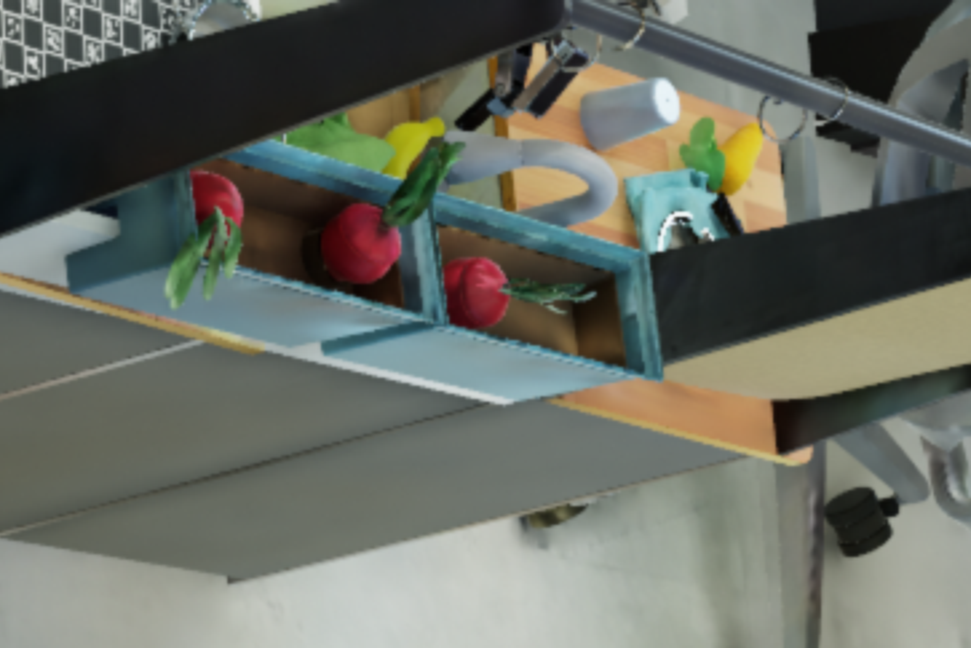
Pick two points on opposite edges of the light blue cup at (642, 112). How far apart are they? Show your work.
Real size ≈ 7.9 cm
Opposite edges: (580, 125), (678, 105)
Apparent size = √((678 − 580)² + (125 − 105)²) = 100 px
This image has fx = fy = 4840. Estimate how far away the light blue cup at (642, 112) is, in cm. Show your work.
Distance from the camera = focal length × real size / apparent size = 4840 × 7.9 / 100 = 382.4 cm
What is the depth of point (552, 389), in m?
3.503
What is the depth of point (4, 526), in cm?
389.9
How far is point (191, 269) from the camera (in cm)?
303.4
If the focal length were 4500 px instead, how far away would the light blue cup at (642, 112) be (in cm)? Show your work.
Distance from the camera = focal length × real size / apparent size = 4500 × 7.9 / 100 = 355.5 cm
